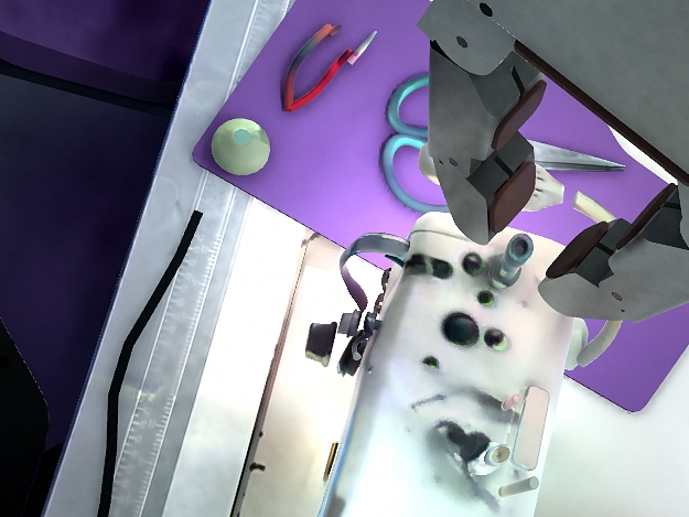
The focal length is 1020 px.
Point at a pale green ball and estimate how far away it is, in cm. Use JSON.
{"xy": [235, 150], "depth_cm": 70.6}
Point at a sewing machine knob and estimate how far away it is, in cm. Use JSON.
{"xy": [318, 353], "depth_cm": 58.1}
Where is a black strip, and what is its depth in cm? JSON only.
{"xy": [105, 503], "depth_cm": 65.3}
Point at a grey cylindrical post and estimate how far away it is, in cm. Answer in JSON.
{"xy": [501, 276], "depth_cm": 50.2}
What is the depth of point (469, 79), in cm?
35.8
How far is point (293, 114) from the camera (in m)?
0.750
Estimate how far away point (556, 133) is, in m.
0.780
